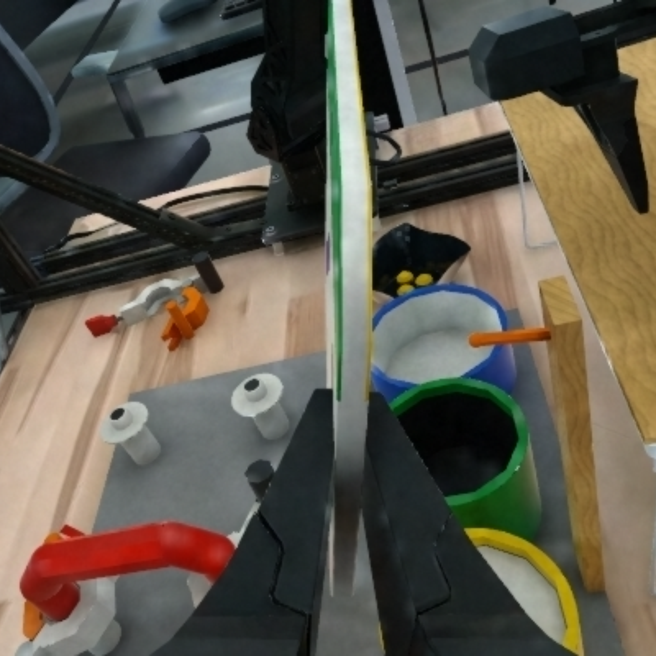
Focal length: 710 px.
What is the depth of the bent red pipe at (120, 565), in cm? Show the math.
True size ≈ 12.7 cm
Edges: (19, 591), (229, 538)
Size in the image = √((229 - 19)² + (591 - 538)²) = 217 px
Distance = focal length · true size / size in the image = 710 · 12.7 / 217 = 41.6 cm
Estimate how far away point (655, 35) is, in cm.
29.8
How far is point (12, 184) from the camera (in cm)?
140.8
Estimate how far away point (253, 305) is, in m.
0.695
